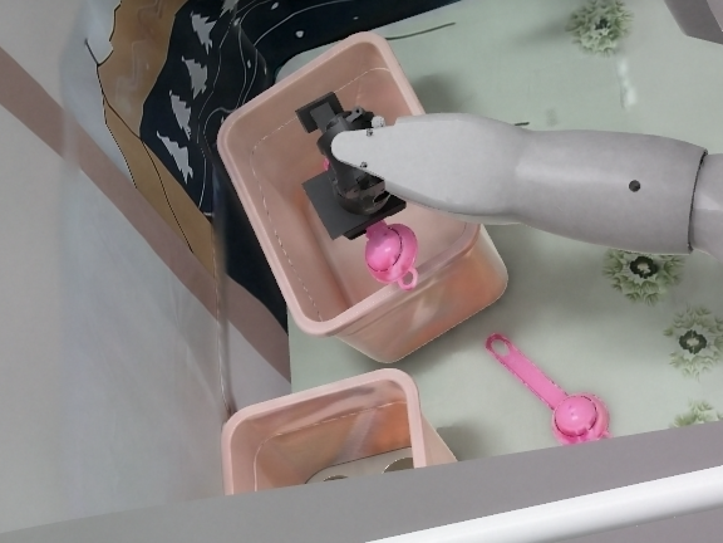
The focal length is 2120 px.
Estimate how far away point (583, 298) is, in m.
2.286
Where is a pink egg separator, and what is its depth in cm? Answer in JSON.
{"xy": [390, 258], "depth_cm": 212.4}
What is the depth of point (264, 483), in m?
2.253
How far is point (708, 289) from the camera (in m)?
2.221
